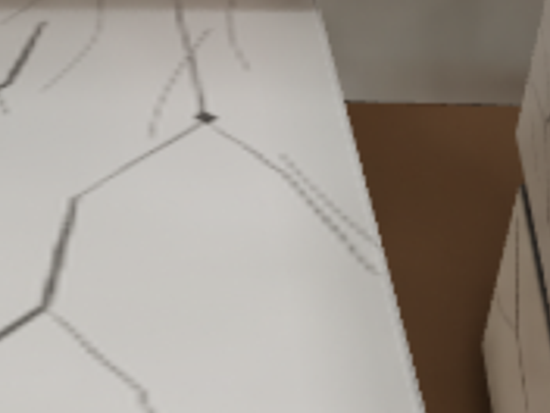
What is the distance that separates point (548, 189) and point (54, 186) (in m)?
0.257

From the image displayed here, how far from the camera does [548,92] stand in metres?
0.462

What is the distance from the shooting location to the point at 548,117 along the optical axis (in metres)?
0.461

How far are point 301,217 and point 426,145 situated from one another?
40.5 cm

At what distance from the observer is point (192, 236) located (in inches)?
8.45

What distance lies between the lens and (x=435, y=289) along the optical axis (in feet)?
1.847

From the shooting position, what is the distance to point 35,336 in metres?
0.192

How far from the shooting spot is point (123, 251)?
210 millimetres

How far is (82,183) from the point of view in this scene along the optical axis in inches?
8.92

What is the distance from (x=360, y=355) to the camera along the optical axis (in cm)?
19.2

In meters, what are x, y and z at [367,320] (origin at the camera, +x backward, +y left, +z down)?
(-0.198, -0.012, 0.015)

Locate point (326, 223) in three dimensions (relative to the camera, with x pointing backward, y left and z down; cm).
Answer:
(-21.9, -0.7, 0.2)

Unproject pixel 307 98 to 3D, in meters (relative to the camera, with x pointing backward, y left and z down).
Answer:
(-0.254, -0.005, -0.018)

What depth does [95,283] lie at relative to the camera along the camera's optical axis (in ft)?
0.667
